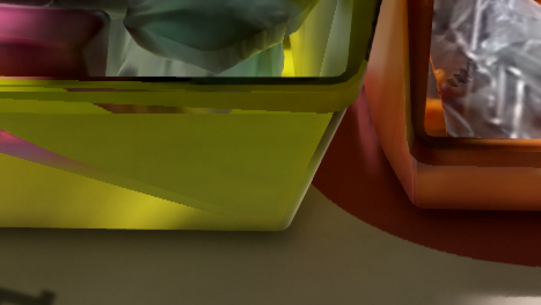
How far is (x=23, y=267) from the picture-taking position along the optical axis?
0.612 ft

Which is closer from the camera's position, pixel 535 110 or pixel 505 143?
pixel 505 143

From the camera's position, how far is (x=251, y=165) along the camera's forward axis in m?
0.165

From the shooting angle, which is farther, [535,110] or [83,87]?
[535,110]

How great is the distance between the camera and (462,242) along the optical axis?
202mm

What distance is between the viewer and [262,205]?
0.185 meters

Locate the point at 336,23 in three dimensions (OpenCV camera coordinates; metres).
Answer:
(0.019, -0.036, 0.158)

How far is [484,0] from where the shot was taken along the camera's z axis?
0.248m

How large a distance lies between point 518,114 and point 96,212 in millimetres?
158

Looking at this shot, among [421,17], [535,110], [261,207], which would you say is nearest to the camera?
[421,17]

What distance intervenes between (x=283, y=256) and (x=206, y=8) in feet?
0.321

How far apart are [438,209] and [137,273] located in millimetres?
114

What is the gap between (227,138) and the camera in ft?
0.503

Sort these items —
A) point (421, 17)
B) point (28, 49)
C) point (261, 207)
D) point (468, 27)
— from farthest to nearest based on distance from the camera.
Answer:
point (468, 27) > point (261, 207) > point (421, 17) > point (28, 49)

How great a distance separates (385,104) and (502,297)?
0.084 meters

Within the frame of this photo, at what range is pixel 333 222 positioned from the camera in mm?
206

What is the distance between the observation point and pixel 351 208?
21.1 centimetres

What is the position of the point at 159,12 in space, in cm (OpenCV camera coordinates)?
(-2.6, -3.3, 13.2)

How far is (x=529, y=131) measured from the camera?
20.7 centimetres

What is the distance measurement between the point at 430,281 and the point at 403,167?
46 millimetres

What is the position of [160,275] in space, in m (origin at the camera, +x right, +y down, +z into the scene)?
(-0.037, 0.042, 0.188)

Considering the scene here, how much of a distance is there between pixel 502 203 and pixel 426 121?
53 mm
